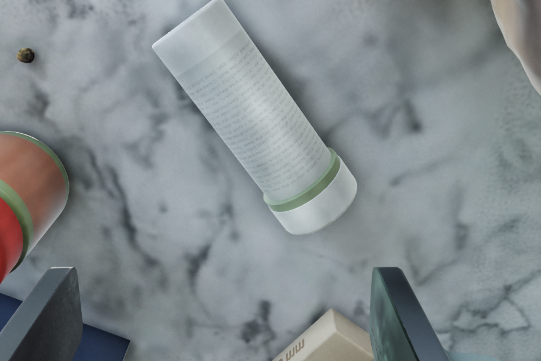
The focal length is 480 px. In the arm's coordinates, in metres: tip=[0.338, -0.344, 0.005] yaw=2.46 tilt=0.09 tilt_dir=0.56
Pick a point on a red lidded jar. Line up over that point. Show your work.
Red lidded jar: pixel (26, 161)
Spot straight below the gripper: (239, 163)
Gap right in the image: about -0.079 m
Gap up in the image: about 0.009 m
Image right, in the arm's axes = (cos(yaw), sin(yaw)) = (cos(2.46), sin(2.46)) = (-0.777, 0.630)
Image up, in the arm's axes = (-sin(yaw), cos(yaw)) = (-0.630, -0.777)
Move = gap right * image right + gap up * image up = -0.079 * (-0.777, 0.630) + 0.009 * (-0.630, -0.777) = (0.056, -0.057) m
Target = tip + move = (0.338, -0.344) + (0.056, -0.057) = (0.394, -0.401) m
Distance to move = sqrt(0.056^2 + (-0.057)^2) = 0.080 m
Lined up before moving (within 0.02 m)? 0.080 >= 0.02, so no
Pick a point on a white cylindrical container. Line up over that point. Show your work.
White cylindrical container: pixel (285, 146)
Spot straight below the gripper: (239, 163)
Gap right in the image: about 0.018 m
Gap up in the image: about 0.021 m
Image right, in the arm's axes = (cos(yaw), sin(yaw)) = (cos(2.46), sin(2.46)) = (-0.777, 0.630)
Image up, in the arm's axes = (-sin(yaw), cos(yaw)) = (-0.630, -0.777)
Move = gap right * image right + gap up * image up = 0.018 * (-0.777, 0.630) + 0.021 * (-0.630, -0.777) = (-0.027, -0.005) m
Target = tip + move = (0.338, -0.344) + (-0.027, -0.005) = (0.311, -0.349) m
Distance to move = sqrt((-0.027)^2 + (-0.005)^2) = 0.027 m
Lined up before moving (within 0.02 m)? 0.027 >= 0.02, so no
